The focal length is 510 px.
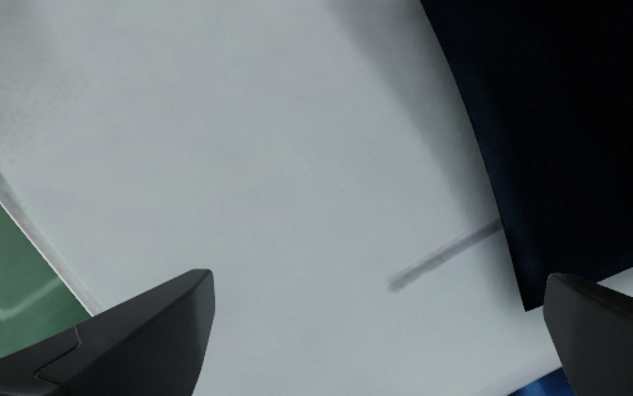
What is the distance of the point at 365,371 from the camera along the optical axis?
17.6 centimetres

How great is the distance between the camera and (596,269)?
0.149 m

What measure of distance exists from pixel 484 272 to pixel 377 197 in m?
0.042

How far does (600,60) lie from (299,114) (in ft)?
0.273

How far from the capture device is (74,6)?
15.6 cm

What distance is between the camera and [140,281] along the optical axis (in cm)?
17.6

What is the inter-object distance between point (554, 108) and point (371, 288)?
7.8 cm

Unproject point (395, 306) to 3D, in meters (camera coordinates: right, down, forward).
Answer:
(0.026, 0.036, 0.169)

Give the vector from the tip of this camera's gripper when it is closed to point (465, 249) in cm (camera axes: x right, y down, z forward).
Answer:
(3.4, -0.5, 5.3)

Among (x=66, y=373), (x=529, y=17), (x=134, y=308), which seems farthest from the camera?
(x=529, y=17)

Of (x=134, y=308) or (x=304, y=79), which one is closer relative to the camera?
(x=134, y=308)

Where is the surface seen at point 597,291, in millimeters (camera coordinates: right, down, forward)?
(51, 17, 93)

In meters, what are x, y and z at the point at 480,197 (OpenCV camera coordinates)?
(0.051, 0.000, 0.158)

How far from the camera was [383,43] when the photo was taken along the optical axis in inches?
5.92

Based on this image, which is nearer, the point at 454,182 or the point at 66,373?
the point at 66,373

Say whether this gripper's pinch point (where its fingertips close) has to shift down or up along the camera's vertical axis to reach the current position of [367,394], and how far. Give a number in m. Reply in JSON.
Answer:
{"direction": "down", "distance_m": 0.047}

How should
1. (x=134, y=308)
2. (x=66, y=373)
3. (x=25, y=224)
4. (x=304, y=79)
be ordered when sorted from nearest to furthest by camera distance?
(x=66, y=373) < (x=134, y=308) < (x=304, y=79) < (x=25, y=224)

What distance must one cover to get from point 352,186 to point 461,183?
0.110 ft

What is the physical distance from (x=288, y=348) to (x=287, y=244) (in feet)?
0.124

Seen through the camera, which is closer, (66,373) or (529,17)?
(66,373)

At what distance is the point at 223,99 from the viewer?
158 millimetres

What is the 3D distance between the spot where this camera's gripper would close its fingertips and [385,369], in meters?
0.076

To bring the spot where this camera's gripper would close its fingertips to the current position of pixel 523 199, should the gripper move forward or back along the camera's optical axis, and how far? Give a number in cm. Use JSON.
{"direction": "forward", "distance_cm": 3.5}

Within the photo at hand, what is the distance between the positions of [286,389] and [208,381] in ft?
0.092

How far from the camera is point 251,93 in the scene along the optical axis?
6.19 inches

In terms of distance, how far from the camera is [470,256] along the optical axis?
0.534 feet

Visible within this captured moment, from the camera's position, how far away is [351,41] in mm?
151
